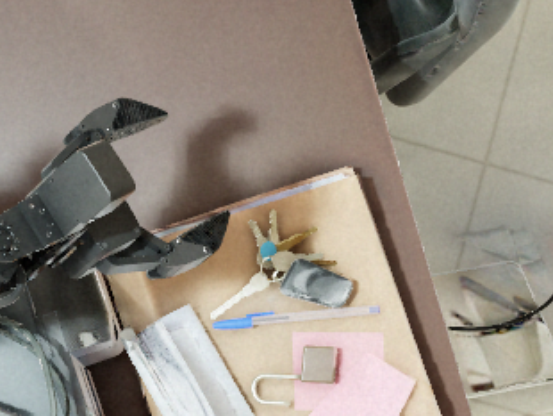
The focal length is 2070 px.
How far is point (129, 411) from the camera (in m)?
1.89
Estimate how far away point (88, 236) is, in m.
1.61
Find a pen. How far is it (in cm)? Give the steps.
Pixel: (277, 318)
Opposite edges: (251, 320), (379, 309)
Size in the image = √((379 − 251)² + (320 − 309)²) = 128 px
Real size ≈ 11.7 cm
Depth = focal length × real size ÷ size in the image = 2070 × 11.7 ÷ 128 = 189.2 cm
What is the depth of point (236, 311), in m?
1.89
